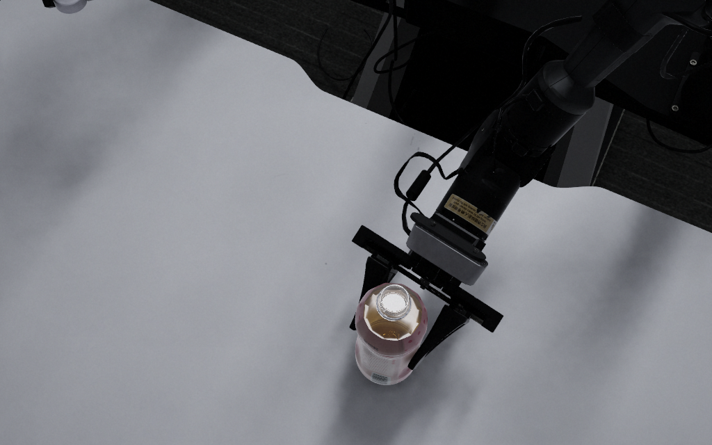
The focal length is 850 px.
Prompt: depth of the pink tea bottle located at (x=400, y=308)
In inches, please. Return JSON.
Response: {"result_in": 29.8}

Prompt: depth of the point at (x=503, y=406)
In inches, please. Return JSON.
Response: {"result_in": 35.9}

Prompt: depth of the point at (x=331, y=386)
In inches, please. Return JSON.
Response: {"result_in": 36.2}

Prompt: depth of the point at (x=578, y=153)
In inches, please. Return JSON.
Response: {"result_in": 59.0}

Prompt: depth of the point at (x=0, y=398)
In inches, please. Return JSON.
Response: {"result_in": 36.1}

